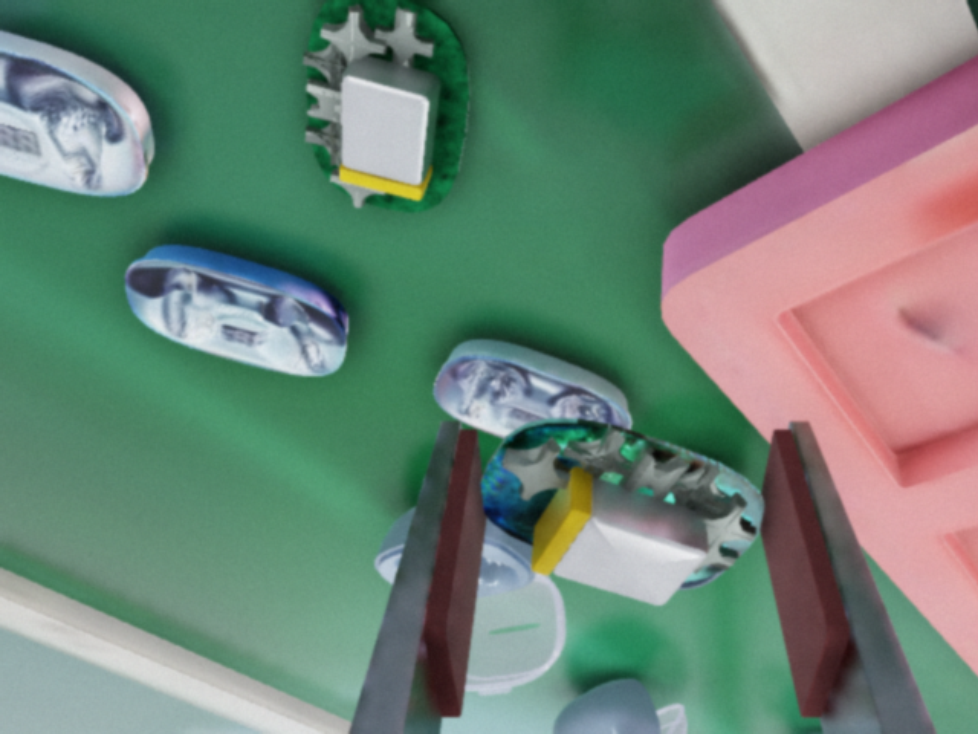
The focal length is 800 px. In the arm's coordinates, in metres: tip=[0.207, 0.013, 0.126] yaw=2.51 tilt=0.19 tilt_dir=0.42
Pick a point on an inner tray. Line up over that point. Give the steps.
Inner tray: pixel (223, 317)
Going straight down, the gripper lands at: (642, 226)
Error right in the picture: about -0.114 m
Error up in the picture: about -0.032 m
Picture right, in the arm's axes = (cos(yaw), sin(yaw)) = (cos(2.51), sin(2.51)) = (-0.807, 0.590)
Picture up, in the arm's axes = (-sin(yaw), cos(yaw)) = (-0.590, -0.807)
Move = error right * picture right + error up * picture up = -0.114 * (-0.807, 0.590) + (-0.032) * (-0.590, -0.807) = (0.111, -0.041) m
Target = tip + move = (0.207, 0.013) + (0.111, -0.041) = (0.318, -0.028) m
Distance to move = sqrt(0.111^2 + (-0.041)^2) = 0.118 m
Already lined up (within 0.02 m)? 0.118 >= 0.02, so no
